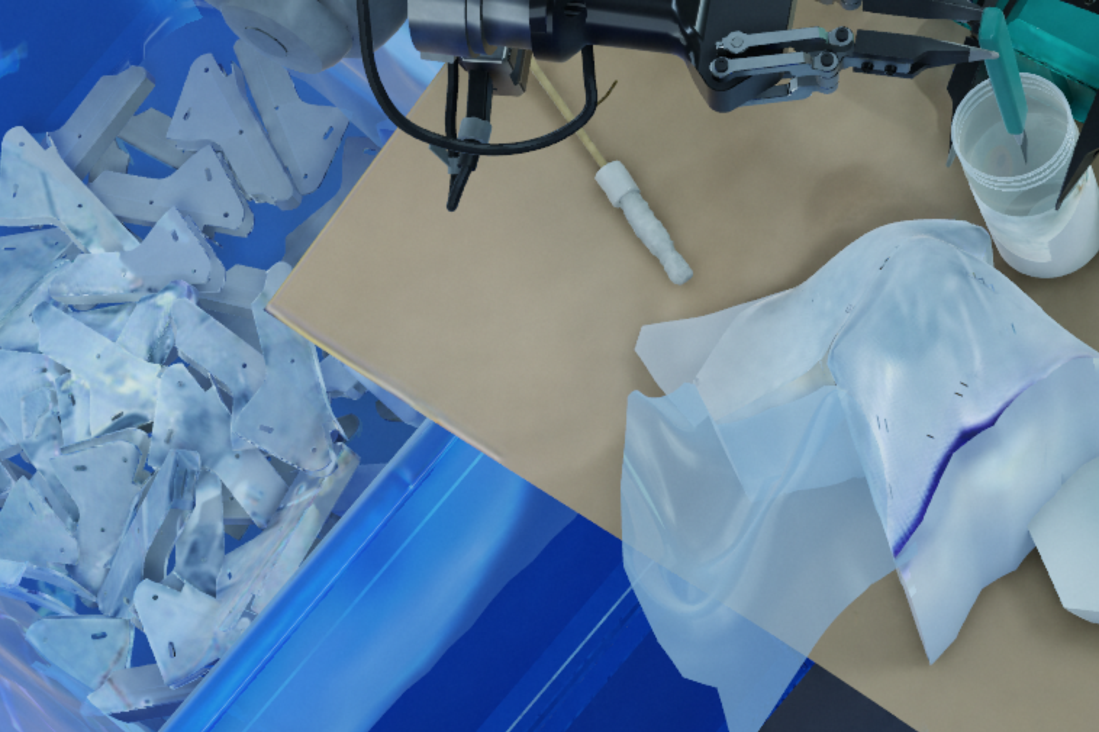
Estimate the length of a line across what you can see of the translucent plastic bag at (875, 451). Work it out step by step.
True span ~ 23.9 cm
Edges: (626, 573), (1090, 347)
Span in pixels = sqrt((1090 - 626)**2 + (573 - 347)**2) = 516 px
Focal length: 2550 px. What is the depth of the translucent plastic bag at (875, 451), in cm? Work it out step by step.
Distance = focal length * true span / span in pixels = 2550 * 23.9 / 516 = 118.1 cm
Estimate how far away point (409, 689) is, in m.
1.586
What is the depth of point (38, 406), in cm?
185.0
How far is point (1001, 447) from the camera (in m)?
1.171
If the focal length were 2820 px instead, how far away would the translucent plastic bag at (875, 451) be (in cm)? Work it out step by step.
Distance = focal length * true span / span in pixels = 2820 * 23.9 / 516 = 130.6 cm
